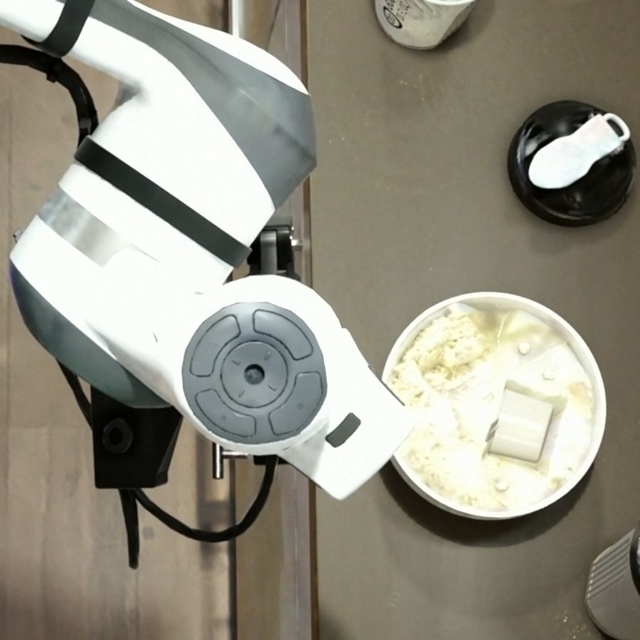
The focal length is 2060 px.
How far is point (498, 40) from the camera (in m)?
1.61
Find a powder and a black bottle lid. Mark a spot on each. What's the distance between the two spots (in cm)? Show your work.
Powder: pixel (550, 480), depth ≈ 147.8 cm
Black bottle lid: pixel (587, 173), depth ≈ 154.6 cm
Offset across the image ≈ 22.9 cm
Depth offset = 154.6 - 147.8 = 6.8 cm
Straight-line distance = √(offset across the image² + depth offset²) = √(22.9² + 6.8²) = 23.9 cm
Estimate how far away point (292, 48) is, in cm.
176.4
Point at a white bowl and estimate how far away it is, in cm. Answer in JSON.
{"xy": [581, 357], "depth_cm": 149.3}
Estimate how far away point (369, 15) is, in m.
1.60
